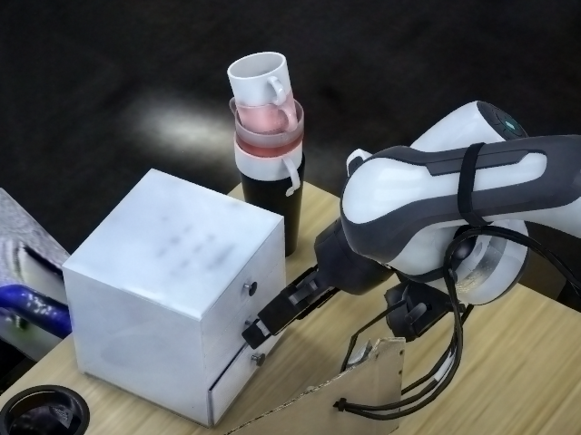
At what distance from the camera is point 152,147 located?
338.8cm

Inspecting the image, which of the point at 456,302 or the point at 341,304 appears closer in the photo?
the point at 456,302

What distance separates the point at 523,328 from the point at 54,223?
1.677 meters

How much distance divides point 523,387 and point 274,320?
299mm

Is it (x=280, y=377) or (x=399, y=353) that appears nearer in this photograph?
(x=399, y=353)

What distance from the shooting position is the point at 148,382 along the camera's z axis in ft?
5.322

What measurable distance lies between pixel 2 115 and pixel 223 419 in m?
1.977

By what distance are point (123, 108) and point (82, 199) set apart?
11.97 inches

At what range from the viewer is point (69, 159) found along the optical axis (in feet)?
11.031

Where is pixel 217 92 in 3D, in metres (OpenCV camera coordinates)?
(-0.163, -0.278, 3.520)

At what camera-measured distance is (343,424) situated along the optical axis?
139.8 centimetres

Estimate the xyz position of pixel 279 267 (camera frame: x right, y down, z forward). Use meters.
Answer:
(-0.012, 0.053, 1.649)

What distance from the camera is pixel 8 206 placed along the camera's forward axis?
2511mm

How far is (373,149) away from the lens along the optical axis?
3370 millimetres

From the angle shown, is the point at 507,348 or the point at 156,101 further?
the point at 156,101

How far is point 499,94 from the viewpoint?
11.479ft

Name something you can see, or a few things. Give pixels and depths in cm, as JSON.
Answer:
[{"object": "red cup", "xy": [268, 154], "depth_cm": 167.5}, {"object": "white mug", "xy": [267, 172], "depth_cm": 169.3}]

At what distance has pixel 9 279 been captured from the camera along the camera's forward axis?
234.0 centimetres
